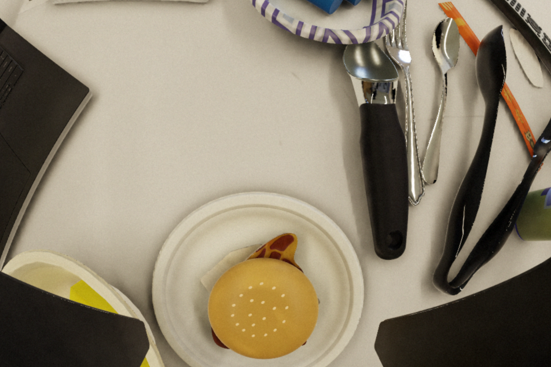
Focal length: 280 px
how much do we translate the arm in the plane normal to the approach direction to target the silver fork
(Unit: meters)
Right by 0.131 meters / up by 0.134 meters.

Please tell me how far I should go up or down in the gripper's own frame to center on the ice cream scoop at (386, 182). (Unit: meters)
Up by 0.026 meters.

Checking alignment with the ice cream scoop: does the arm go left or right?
Right.

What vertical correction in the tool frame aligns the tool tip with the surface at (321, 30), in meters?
Up by 0.137 meters.

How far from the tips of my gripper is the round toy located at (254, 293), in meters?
0.086 meters.

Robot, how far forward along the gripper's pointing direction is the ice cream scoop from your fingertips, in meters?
0.115 meters.

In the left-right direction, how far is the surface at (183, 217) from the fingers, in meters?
Left by 0.059 meters.

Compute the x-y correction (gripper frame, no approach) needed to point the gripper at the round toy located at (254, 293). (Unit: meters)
Left by 0.005 meters / down by 0.033 meters.

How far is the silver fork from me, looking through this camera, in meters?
0.235 meters.

